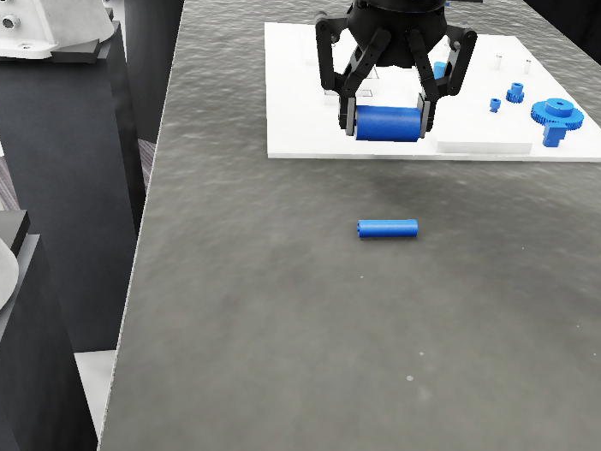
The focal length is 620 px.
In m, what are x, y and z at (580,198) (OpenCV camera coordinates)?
(0.272, -0.026, 0.575)

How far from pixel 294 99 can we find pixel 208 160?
0.506ft

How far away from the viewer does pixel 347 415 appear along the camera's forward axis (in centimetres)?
37.0

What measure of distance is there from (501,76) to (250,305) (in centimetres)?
53.4

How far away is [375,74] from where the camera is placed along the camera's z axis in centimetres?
74.2

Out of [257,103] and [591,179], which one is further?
[257,103]

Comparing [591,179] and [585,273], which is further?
[591,179]

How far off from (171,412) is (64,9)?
0.58 meters

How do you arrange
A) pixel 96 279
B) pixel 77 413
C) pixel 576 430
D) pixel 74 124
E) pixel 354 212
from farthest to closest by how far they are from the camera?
1. pixel 96 279
2. pixel 74 124
3. pixel 77 413
4. pixel 354 212
5. pixel 576 430

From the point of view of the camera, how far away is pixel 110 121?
854 mm

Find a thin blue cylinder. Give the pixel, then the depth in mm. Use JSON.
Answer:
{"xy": [391, 231], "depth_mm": 509}

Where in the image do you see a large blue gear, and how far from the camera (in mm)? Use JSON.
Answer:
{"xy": [543, 115], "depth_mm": 689}

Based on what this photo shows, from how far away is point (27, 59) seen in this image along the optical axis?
786 mm

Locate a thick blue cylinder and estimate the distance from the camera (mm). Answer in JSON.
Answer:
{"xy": [389, 117], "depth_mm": 559}

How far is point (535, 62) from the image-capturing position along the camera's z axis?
86.0 cm

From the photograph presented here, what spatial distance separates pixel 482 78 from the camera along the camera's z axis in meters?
0.80

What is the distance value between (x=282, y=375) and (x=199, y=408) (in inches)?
2.07

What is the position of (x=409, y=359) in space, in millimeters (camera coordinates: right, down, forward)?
(73, 89, 406)

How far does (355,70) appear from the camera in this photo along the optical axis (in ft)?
1.73

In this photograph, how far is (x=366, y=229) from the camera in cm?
50.8
